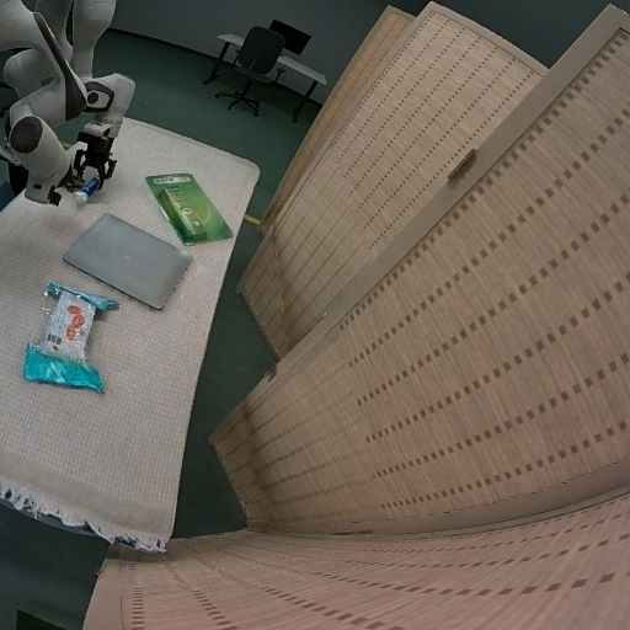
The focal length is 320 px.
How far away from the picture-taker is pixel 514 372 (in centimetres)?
33.9

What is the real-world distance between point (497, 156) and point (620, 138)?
0.169 metres

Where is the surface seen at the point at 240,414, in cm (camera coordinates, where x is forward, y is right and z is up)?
(96.8, -23.5, -31.2)

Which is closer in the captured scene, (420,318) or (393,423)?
(420,318)

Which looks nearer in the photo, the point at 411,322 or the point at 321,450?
the point at 411,322

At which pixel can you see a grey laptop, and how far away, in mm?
[128, 272], 704 mm

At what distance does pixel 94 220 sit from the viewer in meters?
0.736

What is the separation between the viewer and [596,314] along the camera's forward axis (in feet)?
0.844

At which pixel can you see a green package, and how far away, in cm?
[180,209], 89.1 cm

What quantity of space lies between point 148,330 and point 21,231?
1.576 feet

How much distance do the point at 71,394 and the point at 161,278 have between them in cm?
36.4

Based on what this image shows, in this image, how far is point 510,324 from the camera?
345mm

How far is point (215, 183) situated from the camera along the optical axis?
1.101 m

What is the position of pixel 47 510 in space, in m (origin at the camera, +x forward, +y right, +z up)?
(0.355, -0.474, -0.345)

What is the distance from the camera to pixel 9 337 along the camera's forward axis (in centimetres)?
46.6

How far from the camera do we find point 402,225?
0.993 m

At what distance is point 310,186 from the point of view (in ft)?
4.098

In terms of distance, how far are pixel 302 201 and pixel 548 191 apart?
1113mm

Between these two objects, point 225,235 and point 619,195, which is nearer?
point 619,195
